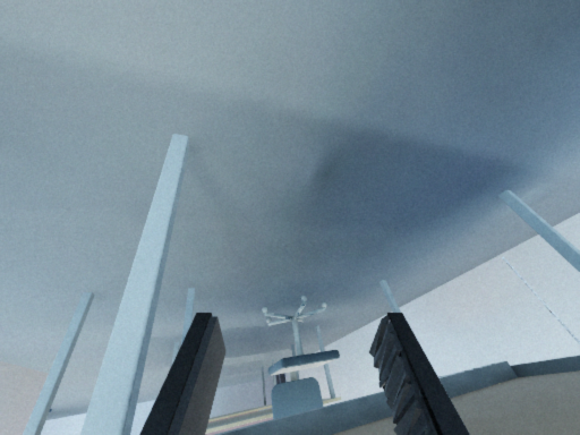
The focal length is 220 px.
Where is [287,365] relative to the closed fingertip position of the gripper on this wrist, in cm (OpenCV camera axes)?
(-2.3, 94.9, 137.6)

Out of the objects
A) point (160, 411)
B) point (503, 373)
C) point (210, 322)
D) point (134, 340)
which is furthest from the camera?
point (503, 373)

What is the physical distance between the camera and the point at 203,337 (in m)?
0.09

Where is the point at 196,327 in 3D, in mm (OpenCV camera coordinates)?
(-38, 45, 90)

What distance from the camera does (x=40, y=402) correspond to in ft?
2.88

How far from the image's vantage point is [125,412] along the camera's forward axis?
24.4 cm

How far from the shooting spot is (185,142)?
1.900 ft

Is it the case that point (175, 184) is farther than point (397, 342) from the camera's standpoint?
Yes

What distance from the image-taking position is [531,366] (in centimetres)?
95.7

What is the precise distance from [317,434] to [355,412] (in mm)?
147

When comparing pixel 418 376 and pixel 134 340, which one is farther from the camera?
pixel 134 340

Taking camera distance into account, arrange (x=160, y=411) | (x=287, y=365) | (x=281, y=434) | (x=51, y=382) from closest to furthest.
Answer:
1. (x=160, y=411)
2. (x=281, y=434)
3. (x=51, y=382)
4. (x=287, y=365)

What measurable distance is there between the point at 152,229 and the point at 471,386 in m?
1.32

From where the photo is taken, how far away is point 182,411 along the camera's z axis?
66mm

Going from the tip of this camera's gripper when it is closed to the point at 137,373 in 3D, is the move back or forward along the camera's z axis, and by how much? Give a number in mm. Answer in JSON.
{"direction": "forward", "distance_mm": 170}

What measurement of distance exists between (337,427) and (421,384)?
0.87 m

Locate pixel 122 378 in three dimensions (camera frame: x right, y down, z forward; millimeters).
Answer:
(-199, 193, 260)

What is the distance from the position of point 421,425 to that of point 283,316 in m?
1.95

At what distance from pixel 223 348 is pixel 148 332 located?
0.29 meters

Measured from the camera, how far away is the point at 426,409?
0.219 ft

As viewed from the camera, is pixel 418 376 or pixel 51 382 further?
pixel 51 382

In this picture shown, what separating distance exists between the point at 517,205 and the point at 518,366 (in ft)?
2.43

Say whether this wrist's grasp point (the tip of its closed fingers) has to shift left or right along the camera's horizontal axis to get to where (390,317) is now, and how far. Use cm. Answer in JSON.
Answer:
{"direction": "right", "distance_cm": 3.9}

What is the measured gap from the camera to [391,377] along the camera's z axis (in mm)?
86

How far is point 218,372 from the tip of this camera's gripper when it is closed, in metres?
0.04

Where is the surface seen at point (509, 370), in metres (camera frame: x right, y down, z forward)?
(1.011, 0.708, 1.005)

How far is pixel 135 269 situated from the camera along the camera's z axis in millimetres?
342
